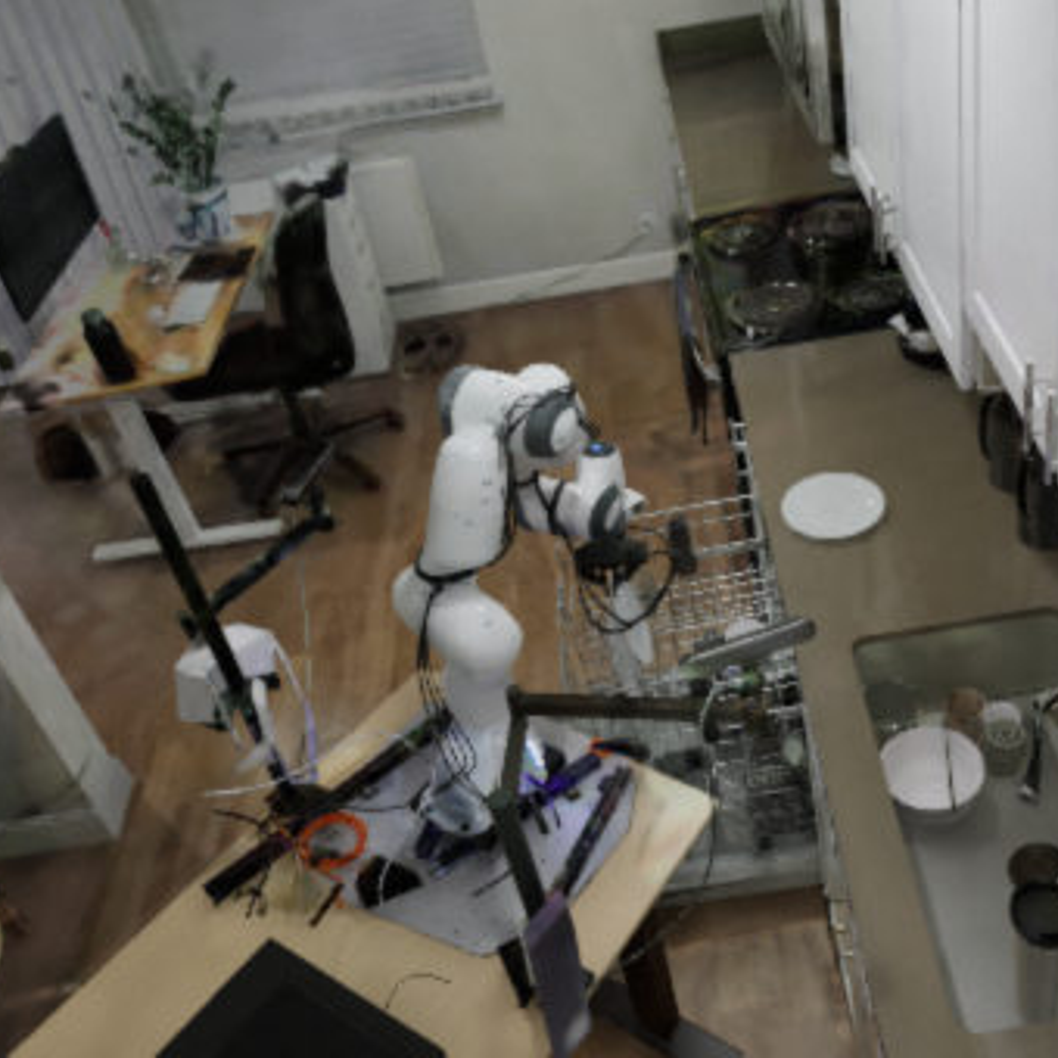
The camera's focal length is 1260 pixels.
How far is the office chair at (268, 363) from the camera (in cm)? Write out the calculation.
Actual size ≈ 59.4 cm
Opposite edges: (171, 398), (351, 334)
Apparent size = √((351 − 171)² + (398 − 334)²) = 191 px
Depth = focal length × actual size / apparent size = 1260 × 59.4 / 191 = 391.9 cm
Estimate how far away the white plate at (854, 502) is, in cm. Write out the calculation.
Actual size ≈ 19.8 cm
Opposite edges: (781, 505), (882, 505)
Apparent size = 882 − 781 = 101 px
Depth = focal length × actual size / apparent size = 1260 × 19.8 / 101 = 247.0 cm
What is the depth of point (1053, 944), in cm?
168.1
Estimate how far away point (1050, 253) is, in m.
1.414
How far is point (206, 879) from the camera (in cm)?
207.1
